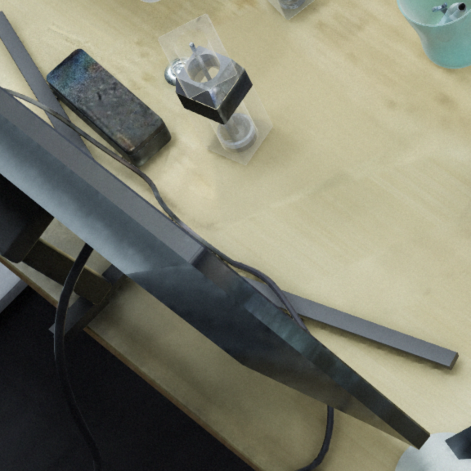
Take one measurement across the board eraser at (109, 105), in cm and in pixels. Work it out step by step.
Physical span ≈ 4.9 cm
Edges: (90, 127), (126, 87)
Span in pixels = √((126 − 90)² + (127 − 87)²) = 54 px
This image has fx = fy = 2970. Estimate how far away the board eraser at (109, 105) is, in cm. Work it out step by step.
Depth = focal length × physical span ÷ span in pixels = 2970 × 4.9 ÷ 54 = 269.5 cm
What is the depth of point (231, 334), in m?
2.18
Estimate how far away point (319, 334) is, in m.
2.49
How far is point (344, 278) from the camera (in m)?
2.51
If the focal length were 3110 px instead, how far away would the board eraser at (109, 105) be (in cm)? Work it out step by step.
Depth = focal length × physical span ÷ span in pixels = 3110 × 4.9 ÷ 54 = 282.2 cm
